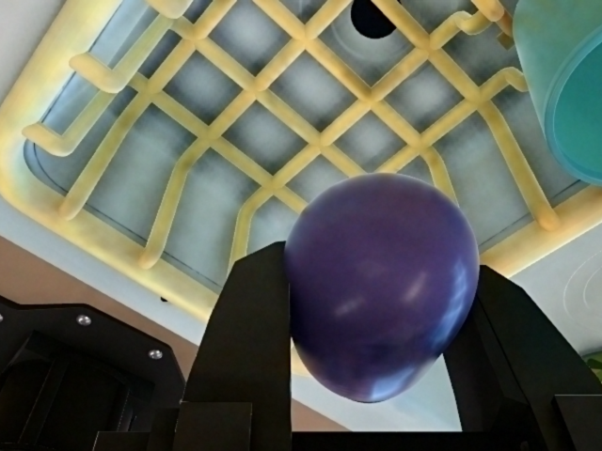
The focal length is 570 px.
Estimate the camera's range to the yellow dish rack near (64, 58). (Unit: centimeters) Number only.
12.8
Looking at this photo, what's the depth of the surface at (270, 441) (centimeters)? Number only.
8.8
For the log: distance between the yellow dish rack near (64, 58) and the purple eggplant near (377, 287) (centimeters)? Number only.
8.8
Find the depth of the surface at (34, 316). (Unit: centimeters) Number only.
34.7
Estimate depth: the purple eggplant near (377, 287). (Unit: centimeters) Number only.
9.7
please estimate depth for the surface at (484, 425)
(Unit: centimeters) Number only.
10.3
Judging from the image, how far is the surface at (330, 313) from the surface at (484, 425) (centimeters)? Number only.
3.4
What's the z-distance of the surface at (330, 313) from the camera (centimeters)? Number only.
10.2
